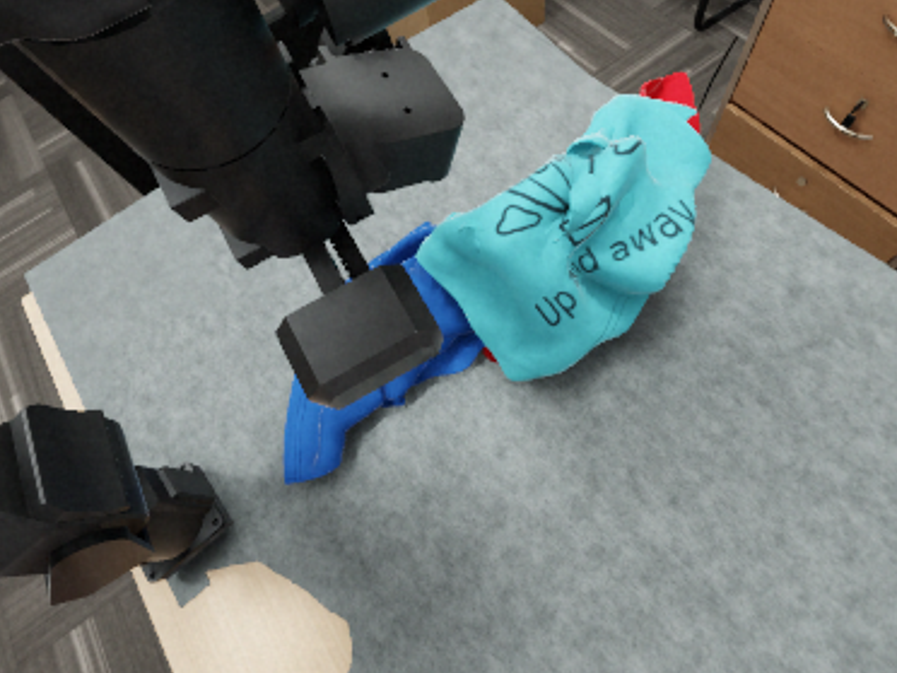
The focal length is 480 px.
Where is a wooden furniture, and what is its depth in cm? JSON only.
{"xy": [787, 75], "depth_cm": 100.8}
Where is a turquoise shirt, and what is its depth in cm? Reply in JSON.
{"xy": [594, 220], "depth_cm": 33.3}
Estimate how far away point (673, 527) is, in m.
0.345
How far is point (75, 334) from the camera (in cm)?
46.9
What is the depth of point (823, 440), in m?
0.355
